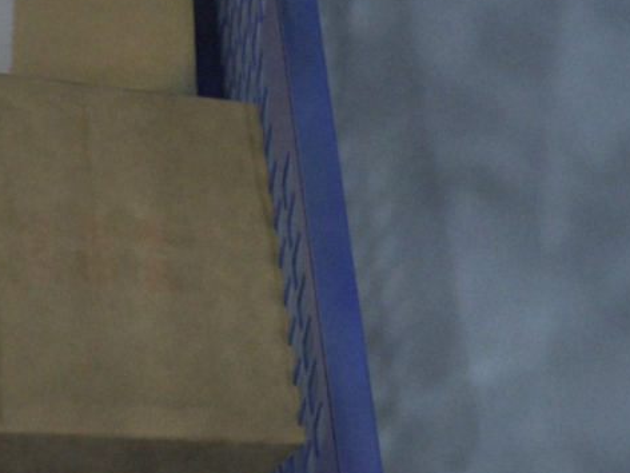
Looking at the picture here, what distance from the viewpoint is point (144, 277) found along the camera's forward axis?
1076 millimetres

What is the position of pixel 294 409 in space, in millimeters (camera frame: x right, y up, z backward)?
(-10, -83, -1081)

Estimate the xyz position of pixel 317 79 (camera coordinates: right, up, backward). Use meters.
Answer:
(0.001, 0.072, -1.033)

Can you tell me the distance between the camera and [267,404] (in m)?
1.075

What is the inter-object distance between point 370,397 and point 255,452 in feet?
0.418

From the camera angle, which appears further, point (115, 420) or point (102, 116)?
point (102, 116)

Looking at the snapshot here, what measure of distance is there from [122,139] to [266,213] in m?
0.082

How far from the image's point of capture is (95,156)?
3.589 ft

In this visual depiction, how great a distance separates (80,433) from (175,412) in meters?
0.049

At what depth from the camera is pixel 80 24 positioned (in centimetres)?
116.9

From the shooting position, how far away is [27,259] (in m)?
1.052

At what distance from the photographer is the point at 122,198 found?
1.090 m

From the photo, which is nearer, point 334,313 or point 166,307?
point 334,313

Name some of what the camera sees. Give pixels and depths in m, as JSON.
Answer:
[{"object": "blue plastic crate", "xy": [283, 54], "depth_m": 1.044}]

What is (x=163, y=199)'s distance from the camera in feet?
3.611

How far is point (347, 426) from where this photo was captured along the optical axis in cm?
95.9

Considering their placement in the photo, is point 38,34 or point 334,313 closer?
point 334,313

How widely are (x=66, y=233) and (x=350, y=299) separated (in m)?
0.159
